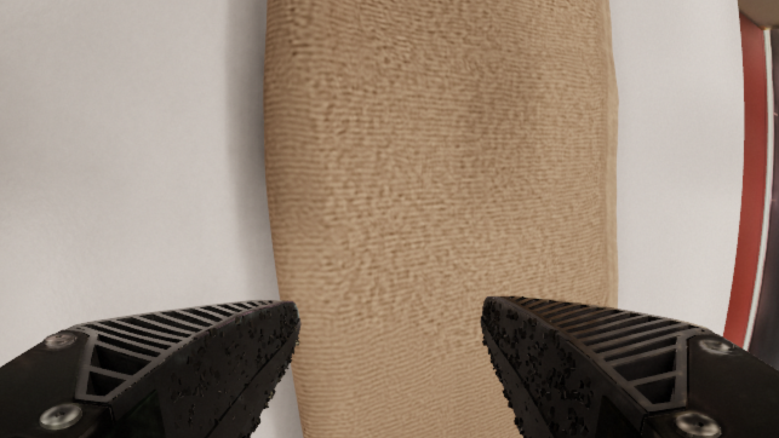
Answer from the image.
What's the sideways correction so the jaws line up with the spot at pixel (32, 260)? Reply in plain English.
Answer: 119 millimeters left or so.
how much further does the gripper need to advance to be level with the spot at pixel (32, 260)
Reply in plain English.
Answer: Something like 8 millimeters.
sideways and vertical correction to aim the gripper at the spot at pixel (735, 21)? Reply in plain English.
Answer: Jog 266 millimeters right and 168 millimeters up.
Operator question: is the spot at pixel (296, 275) to the gripper's left in this view?
Answer: Yep
How far does the arm still need to advance before the fingertips are even with the spot at pixel (735, 21)? Reply in plain English.
Answer: It's 201 millimeters.
Give the vertical distance between the gripper's pointing direction and the spot at pixel (32, 260) in the hand-mounted camera view. Reply in plain English.
Answer: Jog 13 millimeters up.
